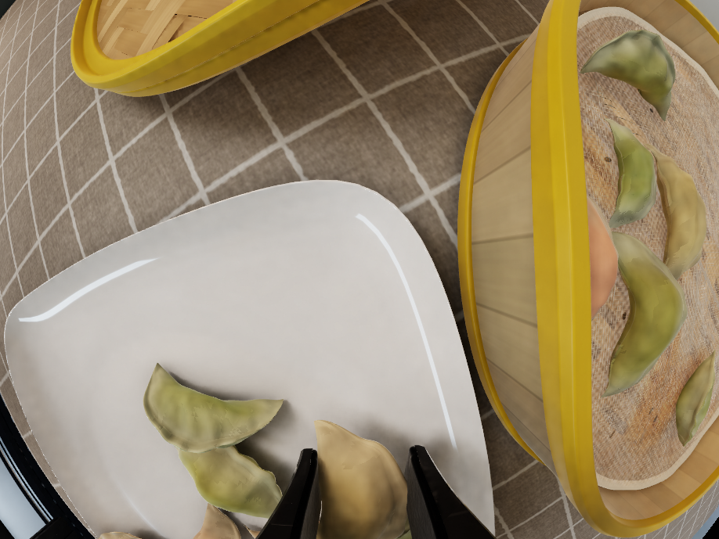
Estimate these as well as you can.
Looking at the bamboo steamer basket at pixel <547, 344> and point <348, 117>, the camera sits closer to the bamboo steamer basket at pixel <547, 344>.
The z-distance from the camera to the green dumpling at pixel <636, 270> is 7 cm.
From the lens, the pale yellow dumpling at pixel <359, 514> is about 7 cm away.
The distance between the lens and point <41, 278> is 12 cm.
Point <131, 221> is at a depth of 12 cm.
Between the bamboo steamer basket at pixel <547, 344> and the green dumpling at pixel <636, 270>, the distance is 5 cm.
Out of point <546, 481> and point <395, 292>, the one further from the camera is point <546, 481>.
